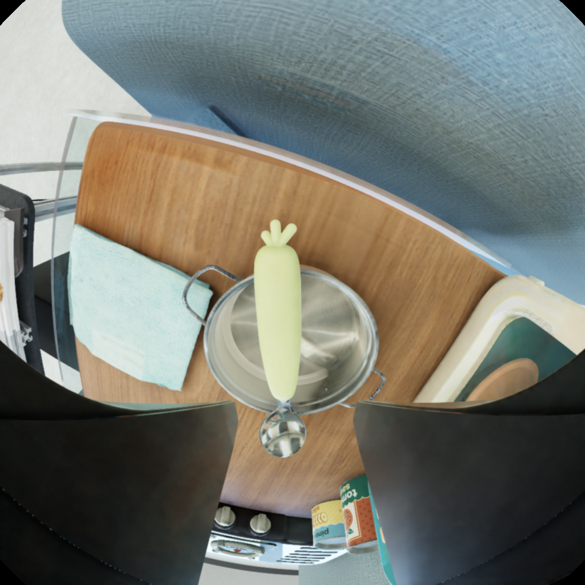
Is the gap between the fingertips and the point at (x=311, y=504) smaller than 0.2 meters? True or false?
False
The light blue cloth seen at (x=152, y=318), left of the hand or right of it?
Left
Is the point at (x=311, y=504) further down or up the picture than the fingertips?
Down
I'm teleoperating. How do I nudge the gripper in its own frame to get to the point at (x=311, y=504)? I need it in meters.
0.024 meters right, 0.284 meters down, 0.083 meters forward
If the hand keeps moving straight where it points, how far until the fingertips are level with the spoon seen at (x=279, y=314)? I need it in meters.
~0.037 meters
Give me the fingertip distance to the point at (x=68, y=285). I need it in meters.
~0.198 meters
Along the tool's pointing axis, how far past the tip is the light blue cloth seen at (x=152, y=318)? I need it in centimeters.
~7.7 centimeters
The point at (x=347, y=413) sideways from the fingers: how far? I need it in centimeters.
4.4 centimeters right
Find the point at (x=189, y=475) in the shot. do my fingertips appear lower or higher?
Higher
